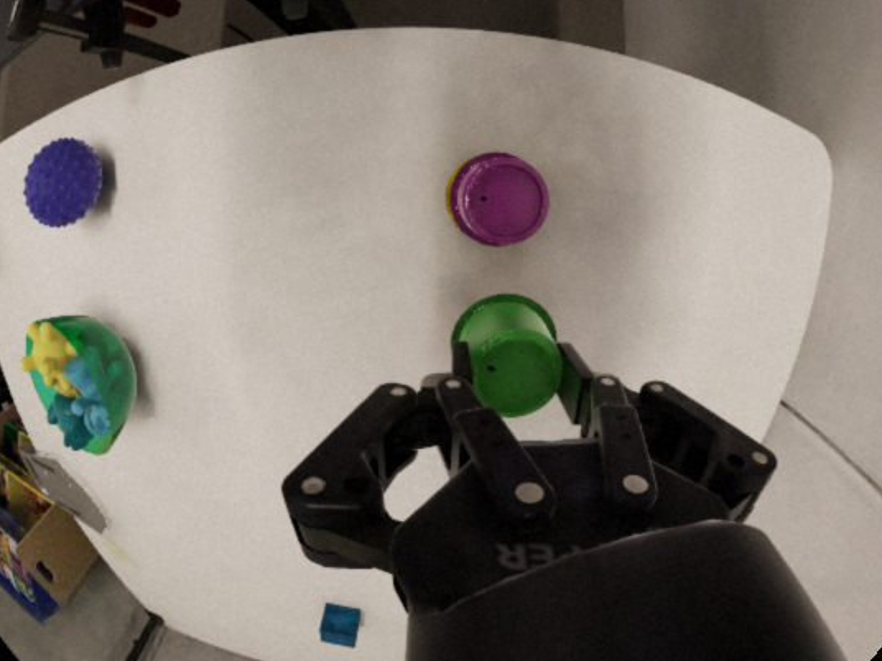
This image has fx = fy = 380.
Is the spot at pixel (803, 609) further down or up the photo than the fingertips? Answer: Down
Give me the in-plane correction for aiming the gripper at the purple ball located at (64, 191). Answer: Left: 351 millimetres; up: 112 millimetres
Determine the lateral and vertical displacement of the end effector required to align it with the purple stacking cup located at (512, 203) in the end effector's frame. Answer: Right: 6 millimetres; up: 69 millimetres
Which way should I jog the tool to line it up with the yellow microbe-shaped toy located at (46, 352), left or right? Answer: Left
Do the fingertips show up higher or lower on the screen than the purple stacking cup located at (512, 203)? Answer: Lower
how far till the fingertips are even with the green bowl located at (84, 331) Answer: Around 62 millimetres
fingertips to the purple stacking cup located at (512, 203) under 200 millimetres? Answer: Yes
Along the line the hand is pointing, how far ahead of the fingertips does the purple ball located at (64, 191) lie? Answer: Around 57 millimetres
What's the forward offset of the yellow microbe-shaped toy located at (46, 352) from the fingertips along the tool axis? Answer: Around 24 millimetres
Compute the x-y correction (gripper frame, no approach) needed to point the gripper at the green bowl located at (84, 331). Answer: Left: 365 millimetres; down: 16 millimetres
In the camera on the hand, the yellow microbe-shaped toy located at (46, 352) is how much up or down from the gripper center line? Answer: Down: 22 millimetres
